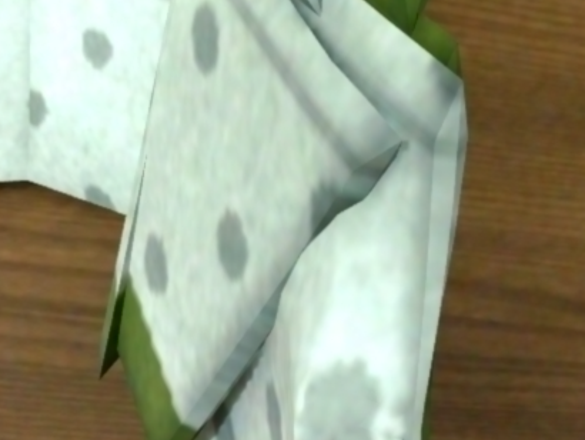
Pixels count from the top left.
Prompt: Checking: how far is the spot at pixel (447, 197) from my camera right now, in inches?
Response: roughly 5.0 in

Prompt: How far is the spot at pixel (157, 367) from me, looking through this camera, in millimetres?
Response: roughly 186 mm

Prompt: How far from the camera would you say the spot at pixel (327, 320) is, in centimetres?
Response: roughly 13.5 cm

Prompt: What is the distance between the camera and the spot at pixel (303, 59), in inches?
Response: roughly 5.5 in

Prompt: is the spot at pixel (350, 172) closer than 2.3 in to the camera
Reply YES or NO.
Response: NO

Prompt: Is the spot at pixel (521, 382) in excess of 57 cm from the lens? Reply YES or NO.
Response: NO

